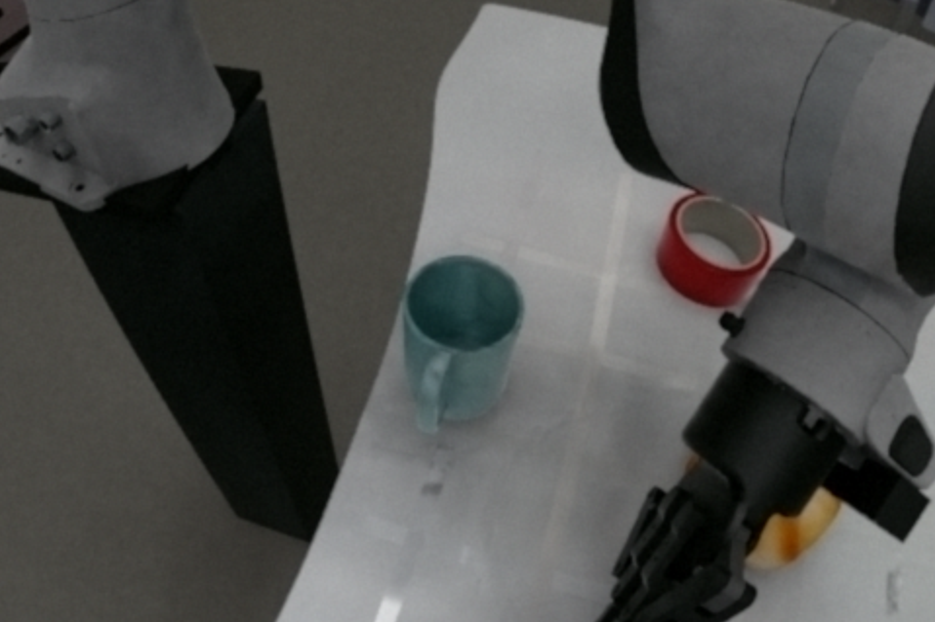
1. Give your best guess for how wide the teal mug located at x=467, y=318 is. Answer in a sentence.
It measures about 2.8 inches.
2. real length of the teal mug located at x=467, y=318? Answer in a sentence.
I make the teal mug located at x=467, y=318 about 4.5 inches.
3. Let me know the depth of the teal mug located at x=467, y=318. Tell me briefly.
About 20.0 inches.
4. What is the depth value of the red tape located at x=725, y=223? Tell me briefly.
Somewhere near 22.7 inches.
